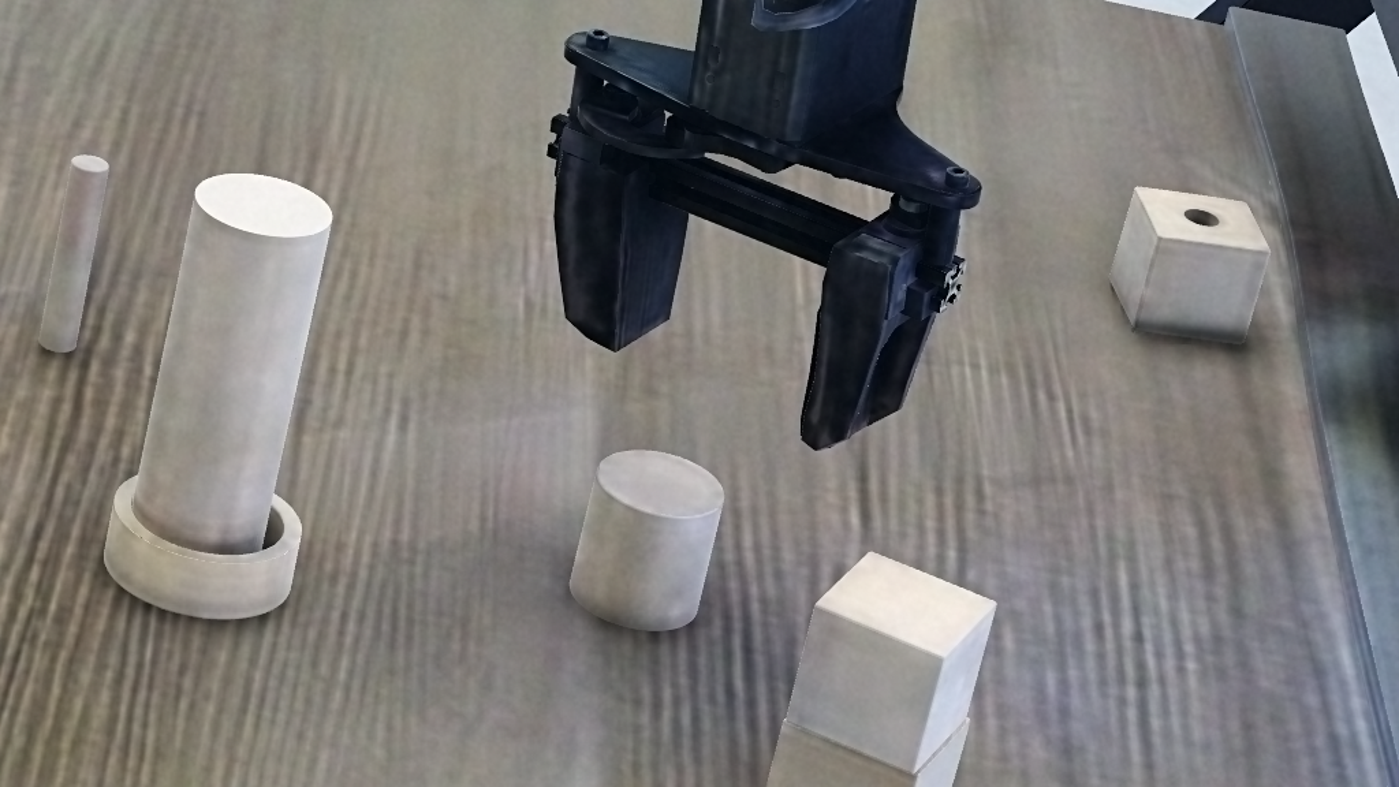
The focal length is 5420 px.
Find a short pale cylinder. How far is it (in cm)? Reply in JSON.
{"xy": [661, 508], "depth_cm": 116.8}
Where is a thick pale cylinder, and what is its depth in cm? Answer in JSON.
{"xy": [235, 357], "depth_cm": 112.1}
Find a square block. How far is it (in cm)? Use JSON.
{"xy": [1196, 275], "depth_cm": 136.9}
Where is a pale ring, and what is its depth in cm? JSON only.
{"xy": [171, 577], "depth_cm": 113.8}
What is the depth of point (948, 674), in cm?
108.7
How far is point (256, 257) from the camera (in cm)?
111.1
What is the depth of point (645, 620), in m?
1.18
